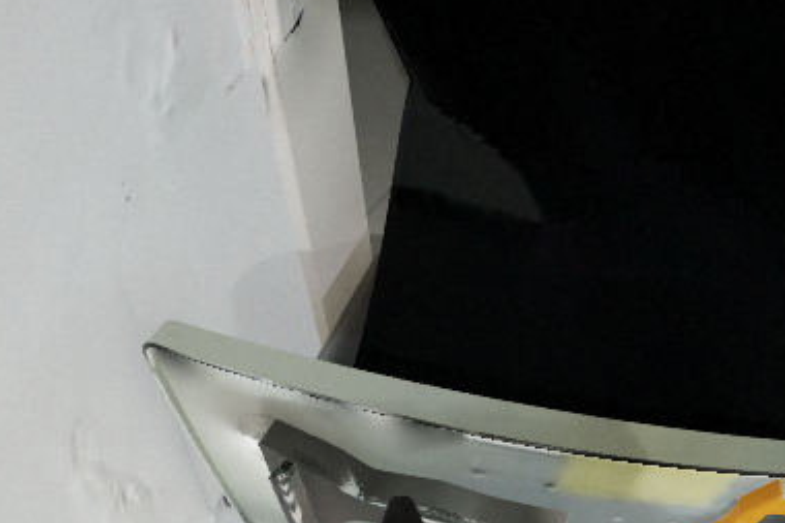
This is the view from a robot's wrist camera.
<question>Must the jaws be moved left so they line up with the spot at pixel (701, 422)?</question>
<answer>nope</answer>
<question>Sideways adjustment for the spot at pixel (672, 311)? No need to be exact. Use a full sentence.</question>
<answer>Lining my fingers up with the spot at pixel (672, 311) takes a sideways move of 8 cm to the right.</answer>
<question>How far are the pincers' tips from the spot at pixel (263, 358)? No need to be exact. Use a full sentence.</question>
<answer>The Euclidean distance from the gripper fingertips to the spot at pixel (263, 358) is 6 cm.</answer>
